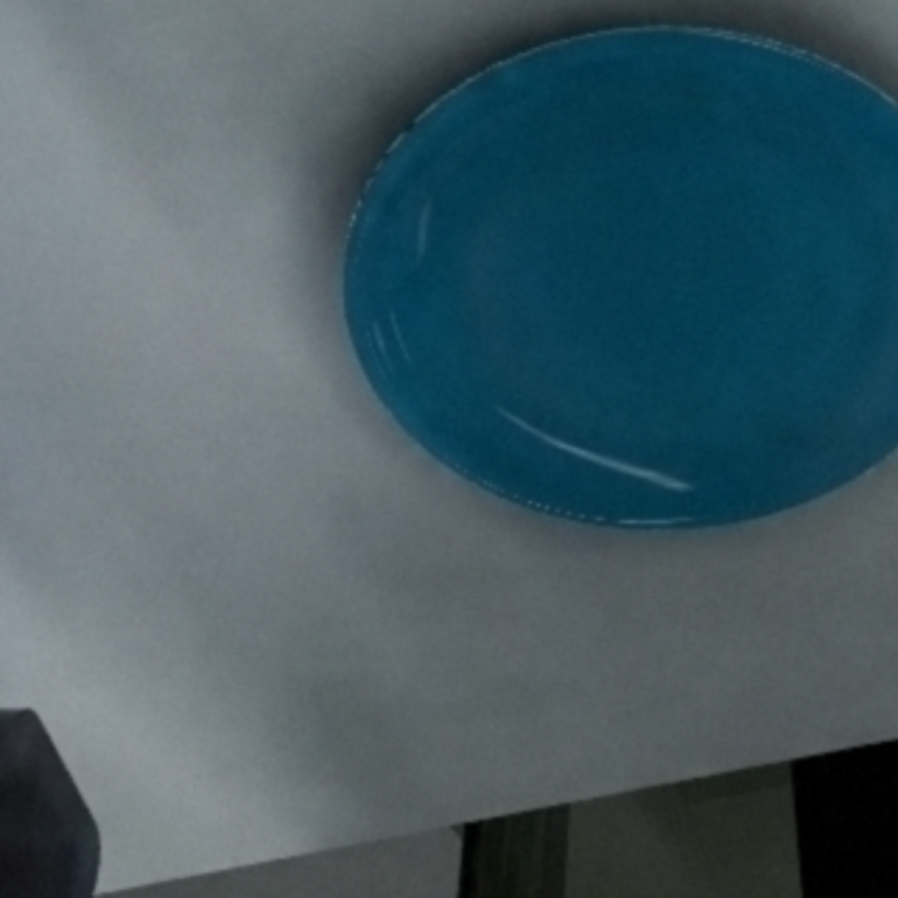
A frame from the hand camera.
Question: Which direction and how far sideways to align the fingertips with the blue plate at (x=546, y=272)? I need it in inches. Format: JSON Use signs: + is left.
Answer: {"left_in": 0.6}

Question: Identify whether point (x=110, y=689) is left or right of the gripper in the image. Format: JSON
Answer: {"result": "left"}

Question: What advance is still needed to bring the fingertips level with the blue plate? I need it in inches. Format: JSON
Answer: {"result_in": 3.8}

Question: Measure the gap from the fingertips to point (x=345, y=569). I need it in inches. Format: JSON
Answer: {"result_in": 6.5}

